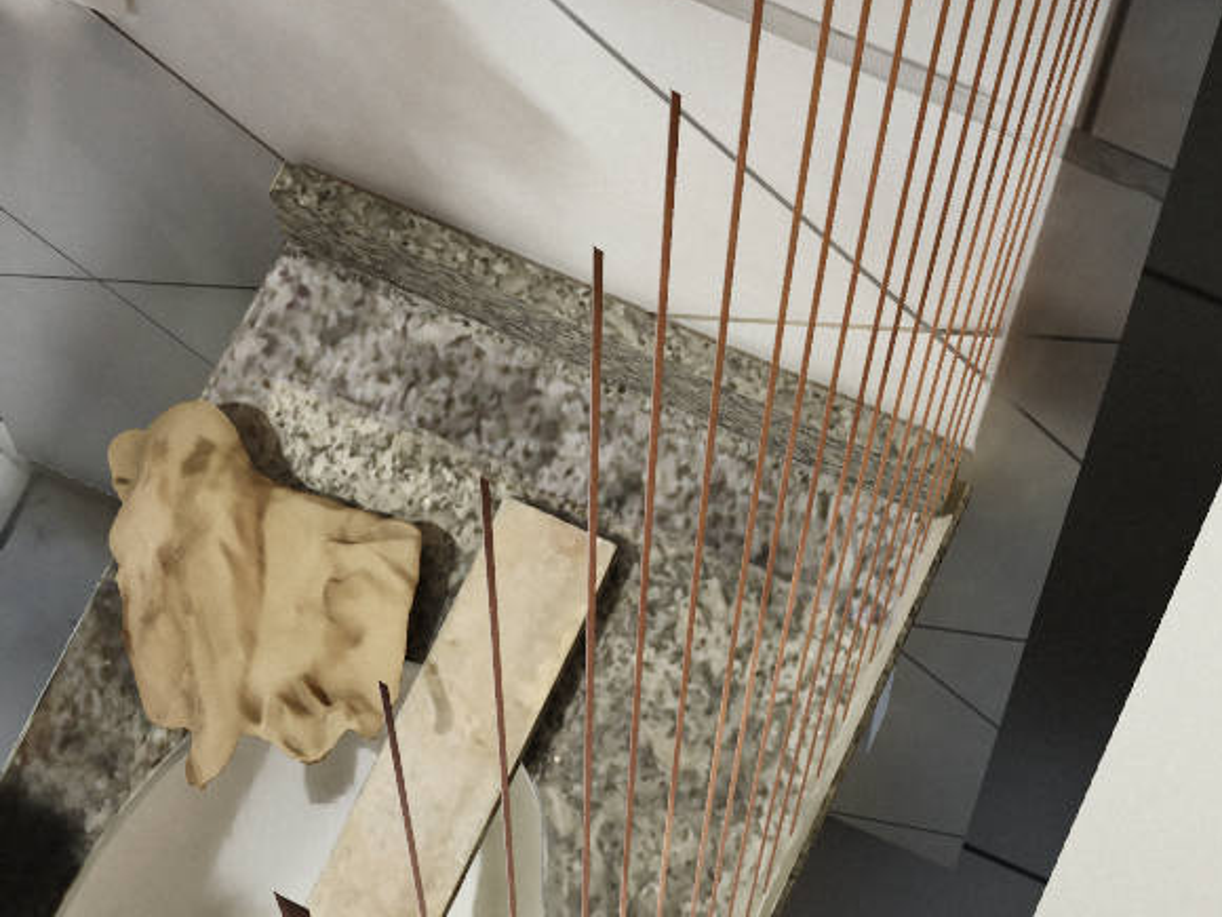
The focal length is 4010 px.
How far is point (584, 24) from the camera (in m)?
1.917
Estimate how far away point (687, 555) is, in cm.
226.6
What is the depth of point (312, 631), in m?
2.221
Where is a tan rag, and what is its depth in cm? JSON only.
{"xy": [228, 620], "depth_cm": 220.2}
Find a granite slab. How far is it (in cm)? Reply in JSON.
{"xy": [428, 247], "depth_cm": 225.0}
